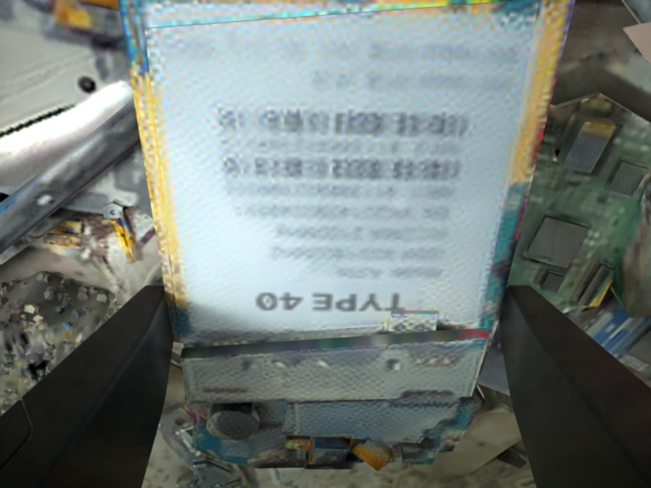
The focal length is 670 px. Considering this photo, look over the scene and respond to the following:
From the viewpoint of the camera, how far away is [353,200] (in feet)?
0.346

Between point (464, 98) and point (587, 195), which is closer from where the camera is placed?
point (464, 98)

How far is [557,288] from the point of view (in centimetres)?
15.6

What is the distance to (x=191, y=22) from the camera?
0.291 ft

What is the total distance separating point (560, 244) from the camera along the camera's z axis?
0.489ft

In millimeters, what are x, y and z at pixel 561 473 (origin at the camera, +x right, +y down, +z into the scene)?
(35, 34, 99)

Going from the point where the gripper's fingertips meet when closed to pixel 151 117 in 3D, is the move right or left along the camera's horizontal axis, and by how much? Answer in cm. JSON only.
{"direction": "left", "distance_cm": 2.6}

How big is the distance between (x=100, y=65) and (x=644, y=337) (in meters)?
0.140

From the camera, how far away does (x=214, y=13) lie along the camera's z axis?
0.289 ft

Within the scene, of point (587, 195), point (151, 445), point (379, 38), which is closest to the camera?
point (379, 38)

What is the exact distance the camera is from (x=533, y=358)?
10.6 centimetres

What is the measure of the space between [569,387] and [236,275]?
5.6cm

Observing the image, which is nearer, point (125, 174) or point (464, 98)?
point (464, 98)

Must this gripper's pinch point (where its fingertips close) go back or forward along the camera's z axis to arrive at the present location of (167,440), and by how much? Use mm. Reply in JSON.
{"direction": "forward", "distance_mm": 62}

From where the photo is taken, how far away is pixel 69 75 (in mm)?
118

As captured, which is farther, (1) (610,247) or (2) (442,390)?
(1) (610,247)

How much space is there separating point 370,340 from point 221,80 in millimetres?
55

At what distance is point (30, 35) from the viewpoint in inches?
4.45

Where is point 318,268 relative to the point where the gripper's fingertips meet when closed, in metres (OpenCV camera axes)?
(-0.002, -0.008, -0.010)

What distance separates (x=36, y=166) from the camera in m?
0.129

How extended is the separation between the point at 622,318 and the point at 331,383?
81 millimetres

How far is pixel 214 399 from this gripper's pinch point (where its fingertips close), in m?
0.029

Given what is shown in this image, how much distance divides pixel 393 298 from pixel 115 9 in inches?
2.65

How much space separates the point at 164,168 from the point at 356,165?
0.096ft

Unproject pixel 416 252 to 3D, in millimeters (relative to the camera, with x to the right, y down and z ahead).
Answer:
(15, 1, 112)

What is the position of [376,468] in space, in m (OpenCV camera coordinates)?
(0.011, 0.049, 0.145)

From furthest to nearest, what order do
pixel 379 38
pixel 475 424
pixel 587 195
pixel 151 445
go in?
pixel 475 424 → pixel 587 195 → pixel 151 445 → pixel 379 38
